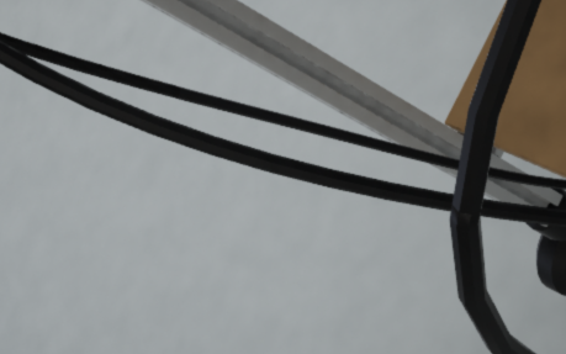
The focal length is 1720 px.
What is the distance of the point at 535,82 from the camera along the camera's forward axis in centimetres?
87.0

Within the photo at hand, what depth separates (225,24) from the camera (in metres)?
0.761

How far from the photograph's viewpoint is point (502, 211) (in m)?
0.414

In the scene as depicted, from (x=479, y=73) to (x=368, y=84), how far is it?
0.308 ft

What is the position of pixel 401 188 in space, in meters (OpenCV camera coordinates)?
(0.027, 0.003, 0.400)

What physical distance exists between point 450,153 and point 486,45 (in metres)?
0.060

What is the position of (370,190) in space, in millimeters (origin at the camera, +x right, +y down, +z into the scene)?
(20, 3, 396)

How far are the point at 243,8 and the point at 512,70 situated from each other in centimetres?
54.7

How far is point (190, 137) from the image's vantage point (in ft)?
1.224

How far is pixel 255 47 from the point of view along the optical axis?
0.769 m

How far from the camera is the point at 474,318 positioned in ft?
0.828

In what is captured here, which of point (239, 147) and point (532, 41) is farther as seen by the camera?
point (532, 41)

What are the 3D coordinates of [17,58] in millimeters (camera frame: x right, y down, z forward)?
(-54, -24, 353)

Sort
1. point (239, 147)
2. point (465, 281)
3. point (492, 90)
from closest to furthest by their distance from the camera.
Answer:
1. point (492, 90)
2. point (465, 281)
3. point (239, 147)

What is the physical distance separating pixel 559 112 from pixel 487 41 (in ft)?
0.214

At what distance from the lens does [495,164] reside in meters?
0.907

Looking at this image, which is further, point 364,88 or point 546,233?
point 546,233

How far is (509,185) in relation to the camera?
36.66 inches

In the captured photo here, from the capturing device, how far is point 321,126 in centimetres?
62.2

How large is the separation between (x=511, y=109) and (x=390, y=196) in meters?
0.486

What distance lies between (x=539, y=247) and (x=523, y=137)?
13.5 cm

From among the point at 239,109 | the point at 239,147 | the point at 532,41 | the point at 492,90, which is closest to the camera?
the point at 492,90

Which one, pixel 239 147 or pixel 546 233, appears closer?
pixel 239 147
